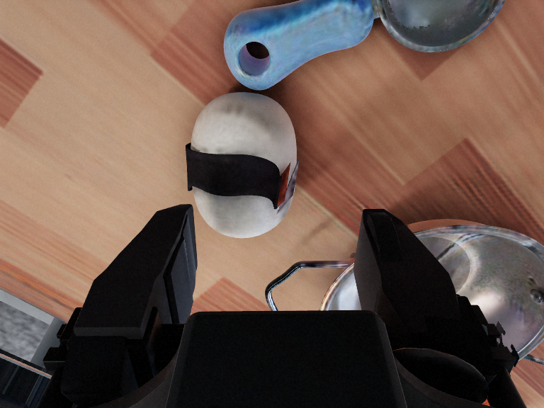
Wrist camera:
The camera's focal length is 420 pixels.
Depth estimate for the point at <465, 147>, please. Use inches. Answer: 6.6
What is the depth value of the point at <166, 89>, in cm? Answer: 15.3
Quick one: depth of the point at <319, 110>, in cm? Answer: 15.8
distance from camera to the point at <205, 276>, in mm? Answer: 203
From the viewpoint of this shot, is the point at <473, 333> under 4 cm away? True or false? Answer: false
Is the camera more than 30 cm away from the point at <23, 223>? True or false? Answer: false
